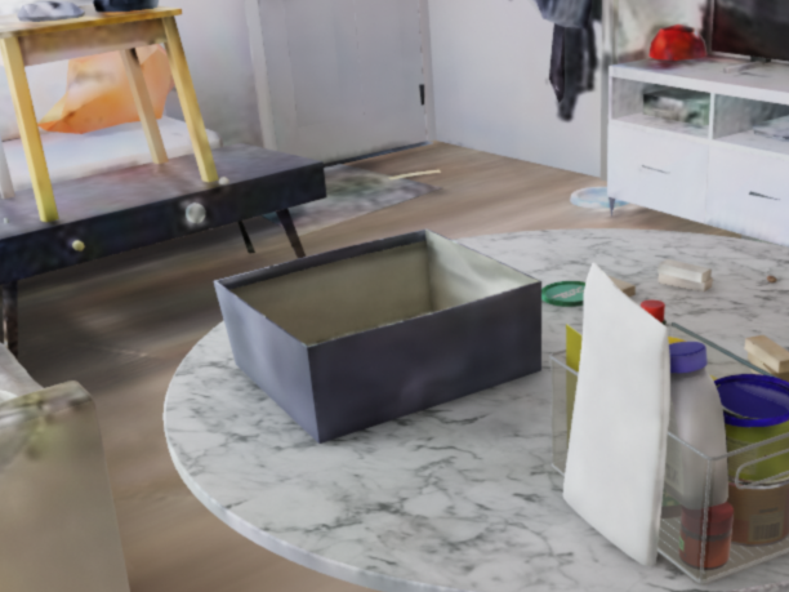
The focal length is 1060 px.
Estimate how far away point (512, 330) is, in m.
1.260
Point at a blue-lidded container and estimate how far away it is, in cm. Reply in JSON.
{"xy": [740, 397], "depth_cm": 93.6}
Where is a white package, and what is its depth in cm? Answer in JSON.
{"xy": [607, 473], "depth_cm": 95.6}
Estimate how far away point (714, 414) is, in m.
0.874
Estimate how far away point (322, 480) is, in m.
1.099
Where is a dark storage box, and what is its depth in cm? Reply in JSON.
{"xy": [382, 348], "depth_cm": 116.7}
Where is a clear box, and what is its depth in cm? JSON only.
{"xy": [714, 524], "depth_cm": 88.6}
